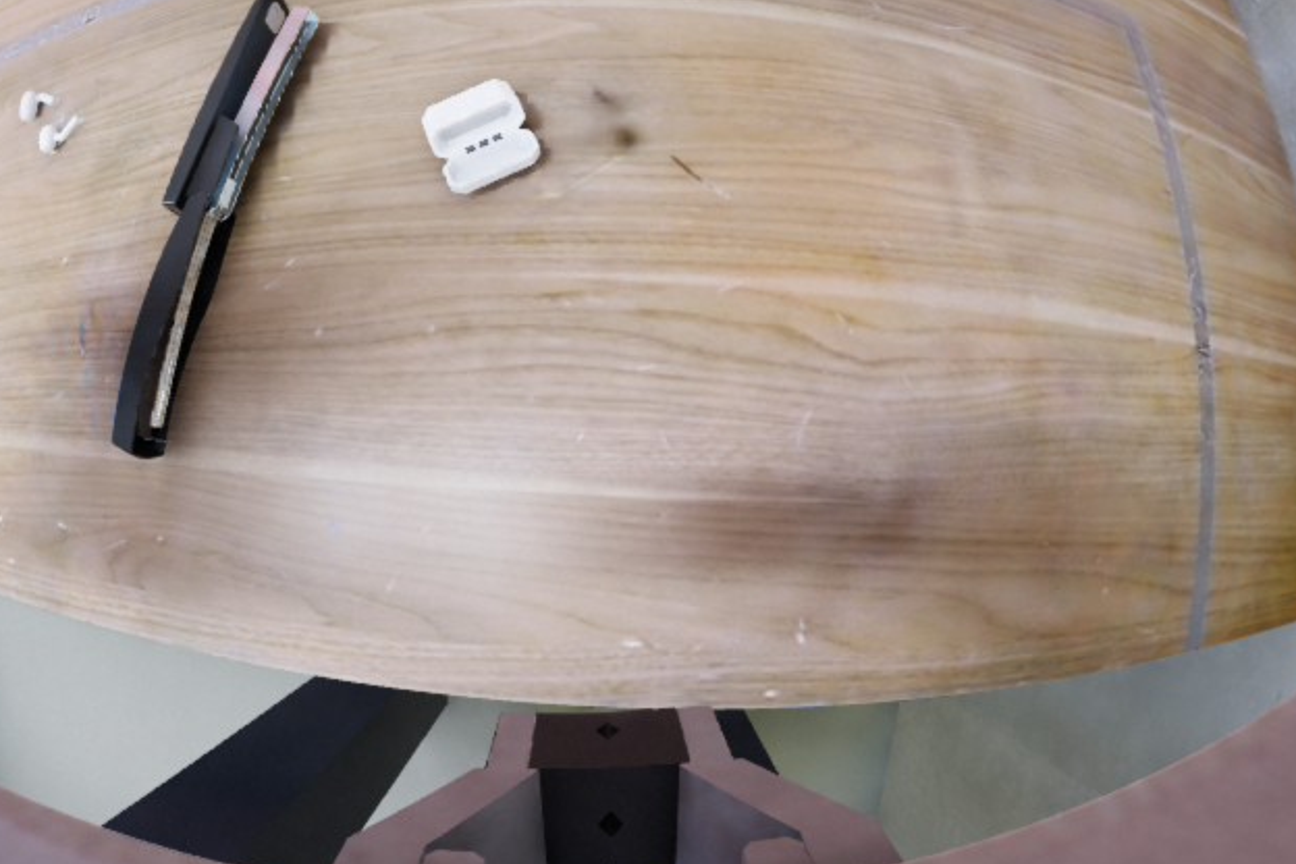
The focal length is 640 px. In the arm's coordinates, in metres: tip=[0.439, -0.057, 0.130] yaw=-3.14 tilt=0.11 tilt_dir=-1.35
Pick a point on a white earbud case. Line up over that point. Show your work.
White earbud case: pixel (489, 123)
Spot straight below the gripper: (607, 547)
Error right in the image ≈ -0.055 m
Error up in the image ≈ 0.219 m
Image right, in the arm's axes = (cos(yaw), sin(yaw)) = (cos(-3.14), sin(-3.14)) = (-1.000, -0.002)
Image up, in the arm's axes = (-sin(yaw), cos(yaw)) = (0.002, -1.000)
Move = error right * image right + error up * image up = -0.055 * (-1.000, -0.002) + 0.219 * (0.002, -1.000) = (0.055, -0.219) m
Target = tip + move = (0.439, -0.057) + (0.055, -0.219) = (0.494, -0.276) m
Length of the move = sqrt(0.055^2 + (-0.219)^2) = 0.226 m
Lined up to begin with (within 0.02 m)? 0.226 >= 0.02, so no
